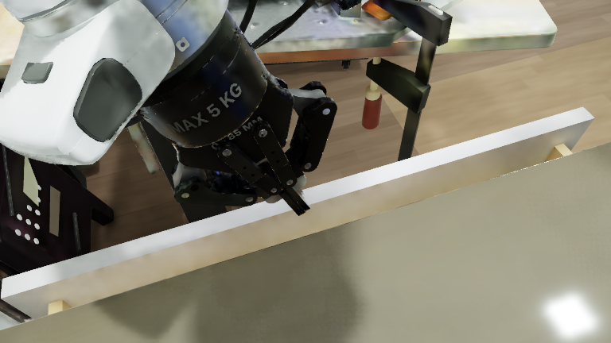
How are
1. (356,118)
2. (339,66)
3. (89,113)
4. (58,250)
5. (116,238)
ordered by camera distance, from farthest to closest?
1. (339,66)
2. (356,118)
3. (116,238)
4. (58,250)
5. (89,113)

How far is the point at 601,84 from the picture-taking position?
176.1 cm

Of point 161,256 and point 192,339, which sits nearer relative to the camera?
point 192,339

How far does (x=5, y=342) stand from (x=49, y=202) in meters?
0.924

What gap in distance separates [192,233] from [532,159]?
0.380 metres

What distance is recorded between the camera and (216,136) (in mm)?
238

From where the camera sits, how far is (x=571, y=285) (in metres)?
0.313

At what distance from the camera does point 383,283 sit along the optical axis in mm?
318

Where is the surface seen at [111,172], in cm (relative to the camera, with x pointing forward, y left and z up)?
(155.9, 69.7, -0.4)

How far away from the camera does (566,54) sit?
1884 mm

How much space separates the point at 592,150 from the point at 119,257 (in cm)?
43.0

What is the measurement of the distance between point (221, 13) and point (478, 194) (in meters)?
0.260

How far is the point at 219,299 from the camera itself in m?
0.314

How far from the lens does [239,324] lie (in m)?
0.303

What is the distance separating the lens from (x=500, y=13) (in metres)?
0.506

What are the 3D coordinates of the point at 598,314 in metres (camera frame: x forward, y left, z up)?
(0.299, -0.202, -0.099)

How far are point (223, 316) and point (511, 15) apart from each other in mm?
456

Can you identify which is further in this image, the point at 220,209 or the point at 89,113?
the point at 220,209

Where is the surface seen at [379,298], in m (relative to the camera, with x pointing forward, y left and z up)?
(0.311, -0.053, -0.091)

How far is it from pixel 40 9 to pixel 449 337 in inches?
11.60

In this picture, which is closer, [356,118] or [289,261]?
[289,261]

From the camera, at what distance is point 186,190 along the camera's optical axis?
29.1cm

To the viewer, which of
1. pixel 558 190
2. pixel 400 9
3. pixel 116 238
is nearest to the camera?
pixel 558 190
